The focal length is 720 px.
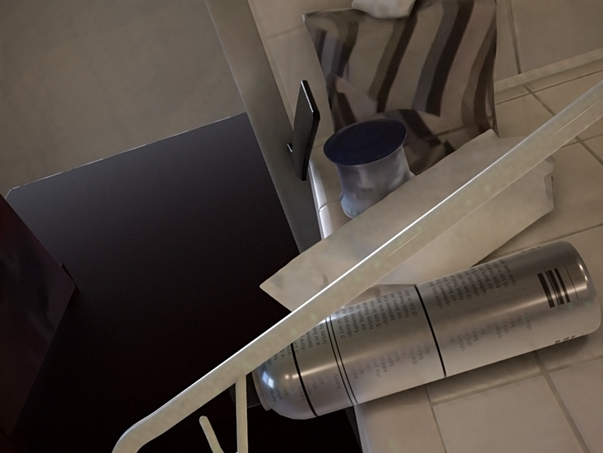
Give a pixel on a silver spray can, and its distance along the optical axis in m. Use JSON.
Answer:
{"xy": [396, 348], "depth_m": 0.379}

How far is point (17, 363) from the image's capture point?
2.812ft

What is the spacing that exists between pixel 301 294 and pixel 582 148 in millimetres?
256

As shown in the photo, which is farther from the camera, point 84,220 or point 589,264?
point 84,220

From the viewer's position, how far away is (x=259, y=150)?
1.320 m

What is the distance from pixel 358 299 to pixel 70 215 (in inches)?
38.37

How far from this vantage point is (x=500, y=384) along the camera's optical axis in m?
0.392

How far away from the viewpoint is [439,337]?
37.7cm

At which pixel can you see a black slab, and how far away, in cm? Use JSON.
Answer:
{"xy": [301, 138], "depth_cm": 56.7}

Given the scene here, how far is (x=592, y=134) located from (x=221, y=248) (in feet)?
2.019

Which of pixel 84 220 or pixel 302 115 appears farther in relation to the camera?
pixel 84 220

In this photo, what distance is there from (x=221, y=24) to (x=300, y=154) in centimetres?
14.8

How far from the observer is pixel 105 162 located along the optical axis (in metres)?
1.511

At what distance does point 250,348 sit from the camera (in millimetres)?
224

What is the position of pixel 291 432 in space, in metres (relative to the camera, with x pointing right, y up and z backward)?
(-0.011, -0.222, -0.784)

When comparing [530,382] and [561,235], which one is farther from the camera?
[561,235]

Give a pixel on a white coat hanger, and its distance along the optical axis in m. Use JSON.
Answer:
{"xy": [492, 186], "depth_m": 0.194}

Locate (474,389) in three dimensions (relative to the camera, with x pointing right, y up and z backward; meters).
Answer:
(0.095, -0.088, -0.394)

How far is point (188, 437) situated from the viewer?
0.777 meters

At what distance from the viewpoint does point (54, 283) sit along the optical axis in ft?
3.331
